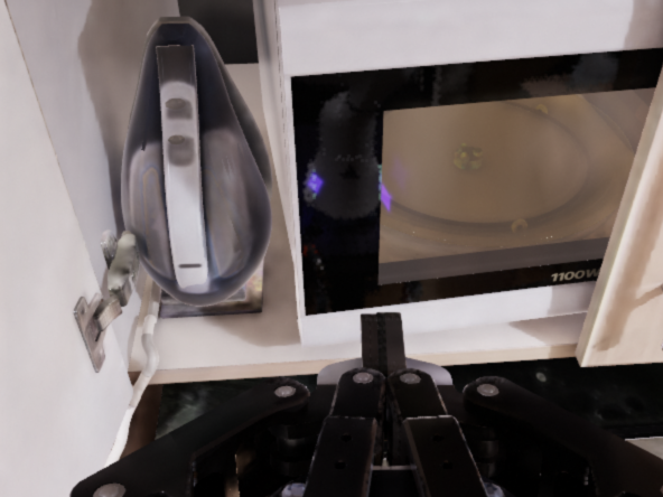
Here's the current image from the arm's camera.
Question: Of point <22, 80> and point <346, 12>, which do my fingertips lie closer to?
Options: point <22, 80> | point <346, 12>
Answer: point <346, 12>

Question: Side offset from my fingertips to point <19, 337>?
Options: right: 200 millimeters | left: 200 millimeters
Answer: left: 200 millimeters

Question: how far away is point <19, 337> from the camera in this shot
Options: 415 millimeters | 878 millimeters
Answer: 415 millimeters

